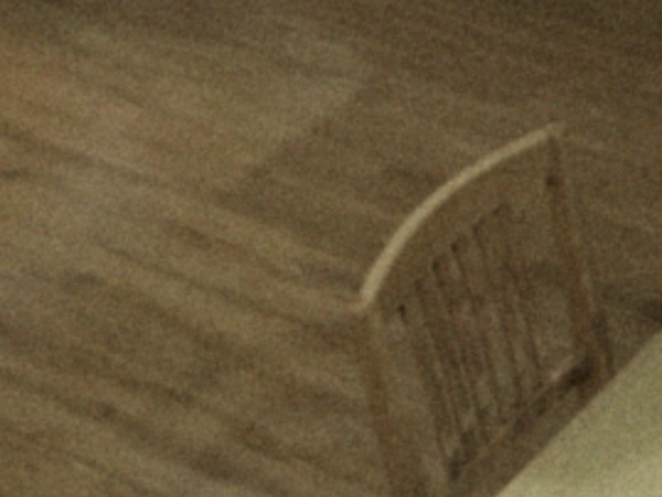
Please tell me the depth of the wooden chair at pixel (x=441, y=222) as seen from the camera. I need it in metres.
~2.64 m.

How far back from the lens is pixel (x=586, y=129)? I need it in metres.
~4.36 m.

Please estimate how far pixel (x=143, y=301) lies from the wooden chair at pixel (x=441, y=222). I need it in metres.
~1.47 m.

